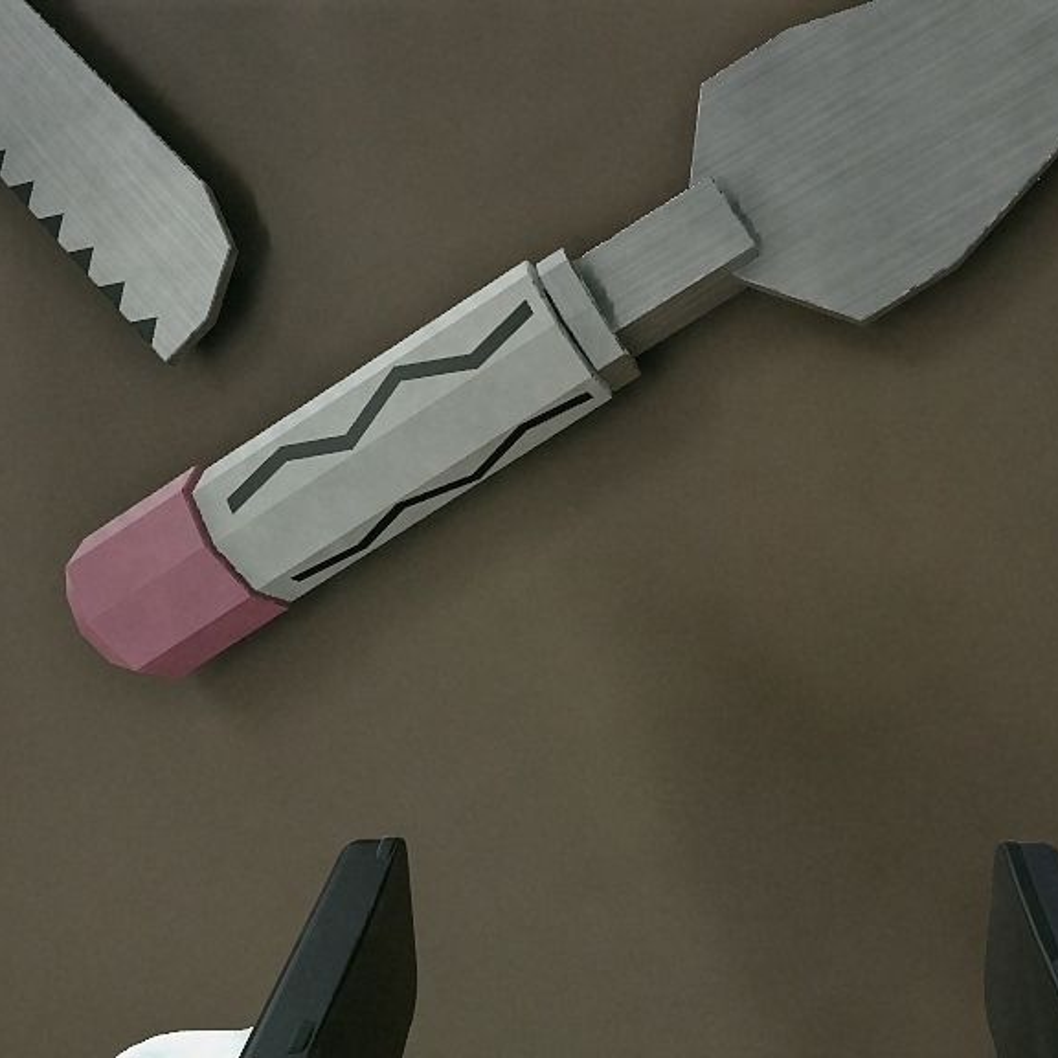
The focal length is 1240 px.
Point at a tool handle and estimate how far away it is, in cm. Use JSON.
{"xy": [447, 377], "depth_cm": 20.6}
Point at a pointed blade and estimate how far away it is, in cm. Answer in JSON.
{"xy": [851, 208], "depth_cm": 21.0}
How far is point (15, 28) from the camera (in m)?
0.27
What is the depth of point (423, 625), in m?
0.23
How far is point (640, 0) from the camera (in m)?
0.25
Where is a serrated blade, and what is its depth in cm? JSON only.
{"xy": [186, 270], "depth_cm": 24.5}
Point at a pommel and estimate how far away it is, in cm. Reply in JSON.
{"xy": [160, 623], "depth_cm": 21.2}
